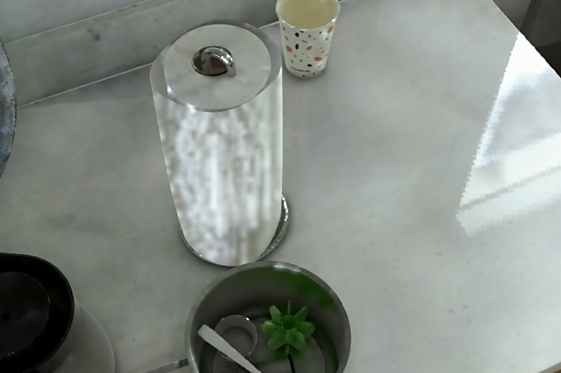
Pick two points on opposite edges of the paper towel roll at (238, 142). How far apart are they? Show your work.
Actual span ≈ 12.9 cm
Edge pixels: (162, 144), (282, 141)
Span in pixels = √((282 - 162)² + (144 - 141)²) = 120 px
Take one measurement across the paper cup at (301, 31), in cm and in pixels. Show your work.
Actual span ≈ 7.2 cm
Edge pixels: (280, 31), (332, 31)
Span in pixels = 332 - 280 = 52 px
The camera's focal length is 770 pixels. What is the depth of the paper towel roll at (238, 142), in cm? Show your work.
Depth = focal length × actual span / span in pixels = 770 × 12.9 / 120 = 82.8 cm
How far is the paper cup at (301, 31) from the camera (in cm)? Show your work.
Depth = focal length × actual span / span in pixels = 770 × 7.2 / 52 = 106.6 cm
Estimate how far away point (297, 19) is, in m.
1.122
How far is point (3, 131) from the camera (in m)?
0.956
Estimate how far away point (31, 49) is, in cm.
104.3
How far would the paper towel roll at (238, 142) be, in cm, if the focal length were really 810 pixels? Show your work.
Depth = focal length × actual span / span in pixels = 810 × 12.9 / 120 = 87.1 cm
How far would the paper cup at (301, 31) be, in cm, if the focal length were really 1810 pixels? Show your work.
Depth = focal length × actual span / span in pixels = 1810 × 7.2 / 52 = 250.6 cm
